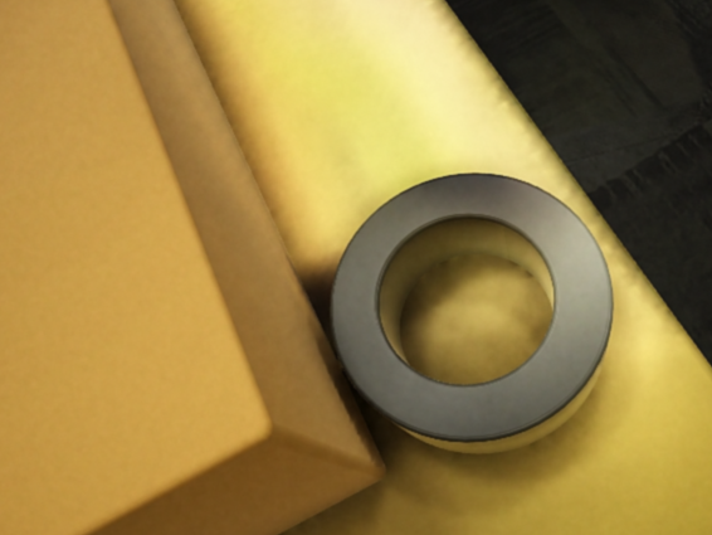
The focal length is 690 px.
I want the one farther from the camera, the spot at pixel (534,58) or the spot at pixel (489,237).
The spot at pixel (534,58)
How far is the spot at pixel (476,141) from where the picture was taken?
0.16 metres
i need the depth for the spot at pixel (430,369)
0.14 metres
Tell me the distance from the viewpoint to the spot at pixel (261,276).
0.12 metres
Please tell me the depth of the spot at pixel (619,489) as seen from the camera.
0.13 metres
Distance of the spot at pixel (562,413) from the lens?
0.12 metres
